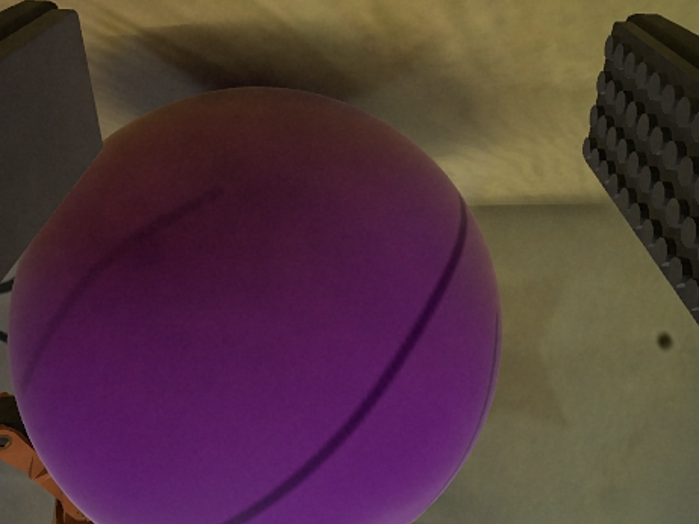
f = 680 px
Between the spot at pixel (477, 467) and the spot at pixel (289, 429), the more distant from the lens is the spot at pixel (477, 467).
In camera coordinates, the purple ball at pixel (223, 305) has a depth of 12.8 cm.
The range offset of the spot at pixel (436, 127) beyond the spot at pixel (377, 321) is 8.8 cm.
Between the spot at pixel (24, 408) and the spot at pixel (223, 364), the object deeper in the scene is the spot at pixel (24, 408).
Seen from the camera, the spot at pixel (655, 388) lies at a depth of 32.2 cm.
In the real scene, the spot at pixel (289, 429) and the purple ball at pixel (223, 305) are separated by 2.7 cm, point to point.
